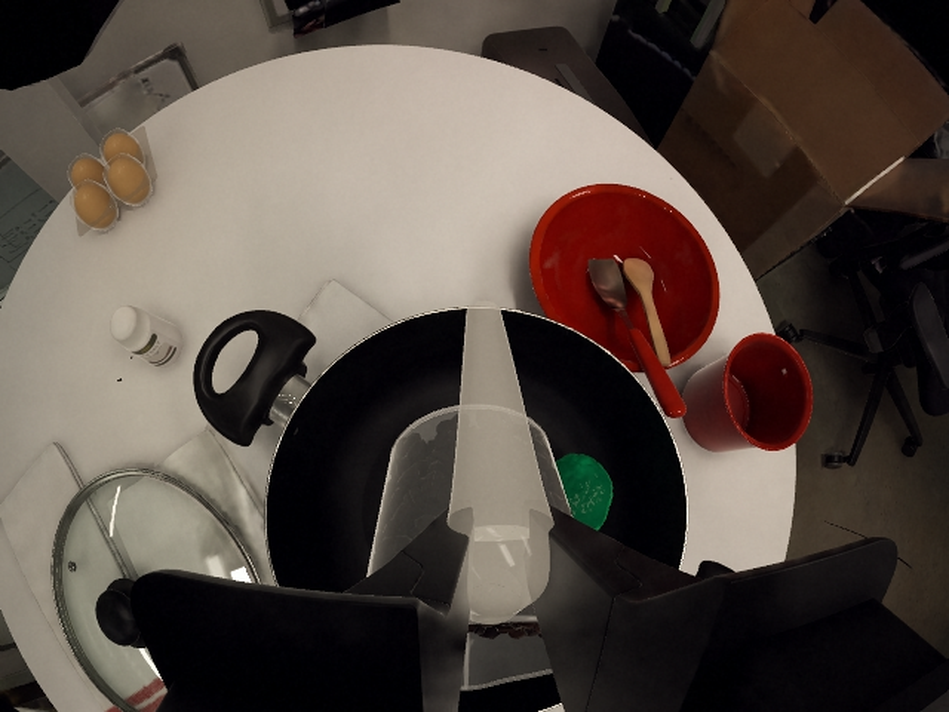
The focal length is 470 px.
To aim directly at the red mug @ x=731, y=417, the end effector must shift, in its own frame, down.
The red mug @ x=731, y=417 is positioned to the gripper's right.
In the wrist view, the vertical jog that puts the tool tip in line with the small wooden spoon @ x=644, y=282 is 58 mm up.
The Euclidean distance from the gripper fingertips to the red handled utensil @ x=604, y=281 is 318 mm.
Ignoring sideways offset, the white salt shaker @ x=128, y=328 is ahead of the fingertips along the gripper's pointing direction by 203 mm.
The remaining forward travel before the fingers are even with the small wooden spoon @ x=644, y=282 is 271 mm.
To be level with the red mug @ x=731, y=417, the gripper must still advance 171 mm.
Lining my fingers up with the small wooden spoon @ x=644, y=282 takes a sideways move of 151 mm right.
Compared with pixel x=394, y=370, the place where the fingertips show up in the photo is lower.
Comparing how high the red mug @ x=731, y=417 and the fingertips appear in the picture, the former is higher.
